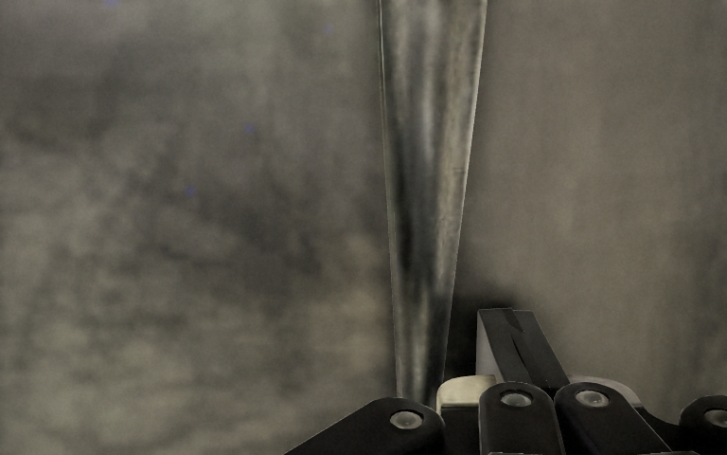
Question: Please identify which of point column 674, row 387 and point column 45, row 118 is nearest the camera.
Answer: Point column 45, row 118

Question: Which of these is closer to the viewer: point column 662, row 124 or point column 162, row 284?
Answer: Point column 162, row 284

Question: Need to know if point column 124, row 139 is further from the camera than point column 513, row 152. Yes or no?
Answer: No

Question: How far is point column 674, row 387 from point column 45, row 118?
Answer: Approx. 15.3 centimeters

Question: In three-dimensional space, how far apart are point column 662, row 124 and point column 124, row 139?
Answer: Approx. 11.3 centimeters

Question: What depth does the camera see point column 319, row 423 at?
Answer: Approx. 16.1 centimeters

